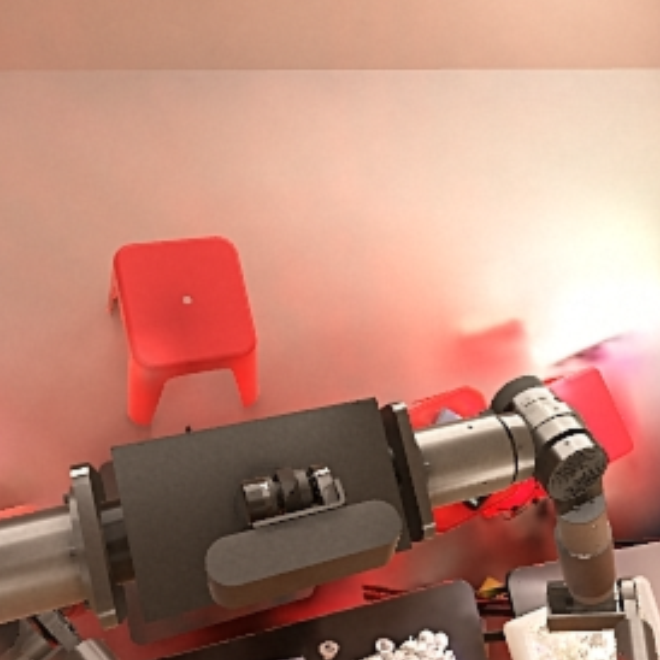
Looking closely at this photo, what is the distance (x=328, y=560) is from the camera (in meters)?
0.530

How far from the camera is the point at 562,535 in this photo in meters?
0.911

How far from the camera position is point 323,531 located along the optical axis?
0.547 meters

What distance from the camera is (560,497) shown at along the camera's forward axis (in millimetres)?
847

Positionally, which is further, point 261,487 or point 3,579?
point 3,579

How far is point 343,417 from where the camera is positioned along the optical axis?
745 millimetres

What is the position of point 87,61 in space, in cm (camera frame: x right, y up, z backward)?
(-68.7, 76.7, -227.5)

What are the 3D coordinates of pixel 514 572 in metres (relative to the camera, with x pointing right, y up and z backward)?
(0.373, -0.493, -1.328)

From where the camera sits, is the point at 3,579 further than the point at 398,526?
Yes

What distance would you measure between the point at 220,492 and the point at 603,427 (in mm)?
1375

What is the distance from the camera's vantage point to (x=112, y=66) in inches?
90.04

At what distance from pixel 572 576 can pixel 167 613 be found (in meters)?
0.603

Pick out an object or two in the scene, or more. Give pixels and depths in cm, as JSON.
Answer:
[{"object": "red stool", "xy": [210, 326], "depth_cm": 164.5}]

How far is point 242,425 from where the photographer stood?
0.722 meters

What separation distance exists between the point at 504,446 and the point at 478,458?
0.039 m

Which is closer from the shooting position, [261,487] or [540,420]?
[261,487]

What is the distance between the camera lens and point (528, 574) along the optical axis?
1332 millimetres

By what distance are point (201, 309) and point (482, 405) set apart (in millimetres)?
719
